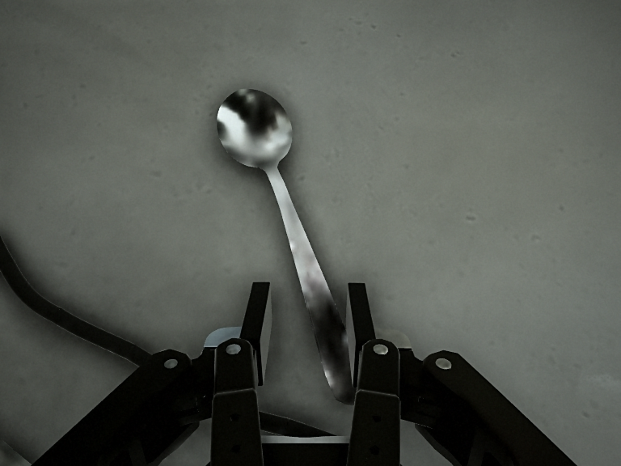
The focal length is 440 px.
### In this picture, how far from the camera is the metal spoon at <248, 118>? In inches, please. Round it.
9 in.

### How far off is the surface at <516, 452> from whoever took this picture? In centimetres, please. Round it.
10 cm.

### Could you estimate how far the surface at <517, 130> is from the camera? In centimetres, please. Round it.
It's 22 cm away.

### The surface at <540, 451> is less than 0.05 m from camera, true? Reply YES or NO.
NO.

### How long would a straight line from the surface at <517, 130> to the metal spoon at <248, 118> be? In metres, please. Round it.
About 0.14 m apart.

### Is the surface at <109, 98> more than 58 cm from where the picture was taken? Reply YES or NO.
NO.

